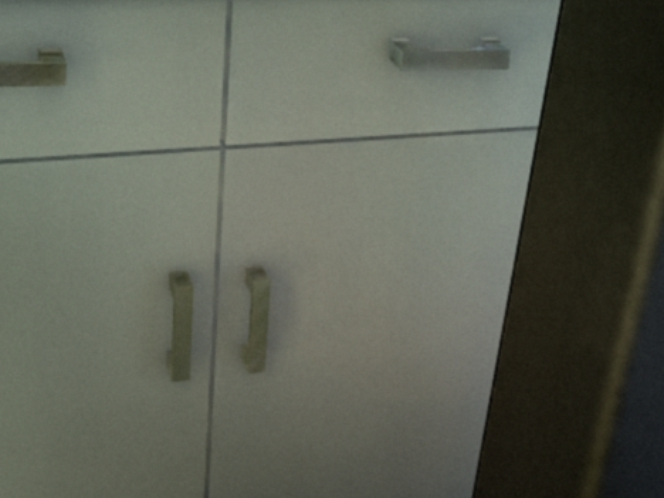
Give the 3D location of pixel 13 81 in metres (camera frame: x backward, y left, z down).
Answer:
(-0.910, 0.227, -0.119)

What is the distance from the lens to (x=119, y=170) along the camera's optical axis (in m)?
1.007

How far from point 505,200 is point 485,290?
0.316 feet

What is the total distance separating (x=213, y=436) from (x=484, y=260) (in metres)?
0.301

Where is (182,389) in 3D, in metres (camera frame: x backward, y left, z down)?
(-1.135, 0.134, 0.126)

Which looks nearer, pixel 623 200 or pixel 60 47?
pixel 623 200

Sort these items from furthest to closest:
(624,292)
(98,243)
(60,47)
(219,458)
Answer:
(219,458) > (98,243) > (60,47) > (624,292)

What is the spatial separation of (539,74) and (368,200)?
187 millimetres

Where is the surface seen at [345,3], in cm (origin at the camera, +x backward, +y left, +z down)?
(-99.9, -1.1, -19.5)

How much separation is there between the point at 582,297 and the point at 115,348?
61.7 centimetres

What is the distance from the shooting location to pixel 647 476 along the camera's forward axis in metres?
0.571

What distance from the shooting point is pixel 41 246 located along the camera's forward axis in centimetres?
101.8

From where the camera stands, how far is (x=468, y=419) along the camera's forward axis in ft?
4.178

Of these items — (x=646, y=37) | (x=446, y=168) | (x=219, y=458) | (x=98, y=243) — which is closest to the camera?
(x=646, y=37)

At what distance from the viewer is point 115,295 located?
41.86 inches

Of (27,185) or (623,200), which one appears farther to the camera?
(27,185)

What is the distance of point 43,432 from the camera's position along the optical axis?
110.8 cm

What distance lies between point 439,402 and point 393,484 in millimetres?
104

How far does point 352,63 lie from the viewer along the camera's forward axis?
1.027m

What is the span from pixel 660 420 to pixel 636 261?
3.49 inches

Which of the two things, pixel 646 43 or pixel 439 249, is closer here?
pixel 646 43

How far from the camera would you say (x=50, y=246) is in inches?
40.17

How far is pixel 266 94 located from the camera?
1016 millimetres
